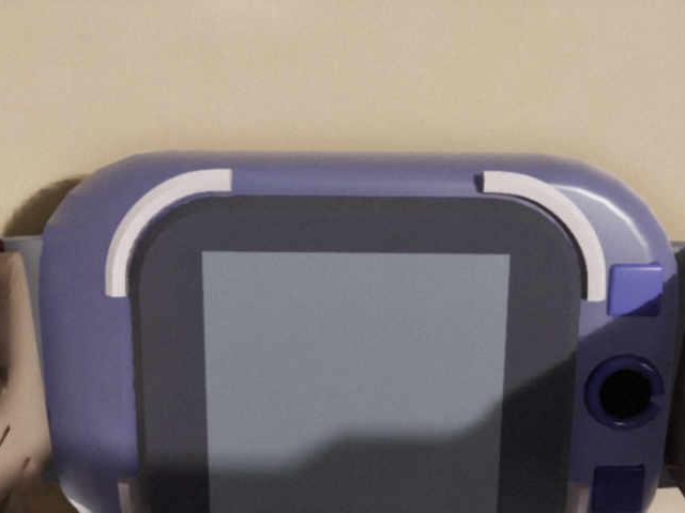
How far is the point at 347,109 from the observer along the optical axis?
0.325ft

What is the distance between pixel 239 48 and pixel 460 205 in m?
0.046

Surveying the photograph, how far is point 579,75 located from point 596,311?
0.133 feet

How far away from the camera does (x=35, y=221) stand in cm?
10.3

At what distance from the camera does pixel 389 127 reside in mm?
99

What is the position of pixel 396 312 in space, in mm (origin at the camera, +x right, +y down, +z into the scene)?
(5, 5, 67)

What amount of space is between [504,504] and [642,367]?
0.017 metres

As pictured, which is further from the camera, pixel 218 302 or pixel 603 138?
pixel 603 138

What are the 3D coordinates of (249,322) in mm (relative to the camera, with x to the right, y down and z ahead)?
(-8, 6, 67)

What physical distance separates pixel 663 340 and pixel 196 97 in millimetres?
62

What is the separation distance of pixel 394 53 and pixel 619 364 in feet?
0.160

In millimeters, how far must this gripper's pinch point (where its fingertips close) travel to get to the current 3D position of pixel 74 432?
28

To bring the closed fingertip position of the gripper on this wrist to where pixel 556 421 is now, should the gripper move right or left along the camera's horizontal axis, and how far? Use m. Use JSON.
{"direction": "right", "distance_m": 0.017}

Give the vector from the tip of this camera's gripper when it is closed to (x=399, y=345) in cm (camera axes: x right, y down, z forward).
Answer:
(0.3, -0.2, -0.6)

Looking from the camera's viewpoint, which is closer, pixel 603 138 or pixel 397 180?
pixel 397 180

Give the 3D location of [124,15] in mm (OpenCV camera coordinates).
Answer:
(-27, -30, 98)

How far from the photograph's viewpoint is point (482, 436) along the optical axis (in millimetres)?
69

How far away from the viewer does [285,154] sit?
71mm

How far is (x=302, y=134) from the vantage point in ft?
0.327

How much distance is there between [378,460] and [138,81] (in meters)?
0.058

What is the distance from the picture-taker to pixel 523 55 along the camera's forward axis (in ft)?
0.319

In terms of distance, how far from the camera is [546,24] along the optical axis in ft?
0.316

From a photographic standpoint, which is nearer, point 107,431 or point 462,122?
point 107,431

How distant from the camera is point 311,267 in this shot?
66mm
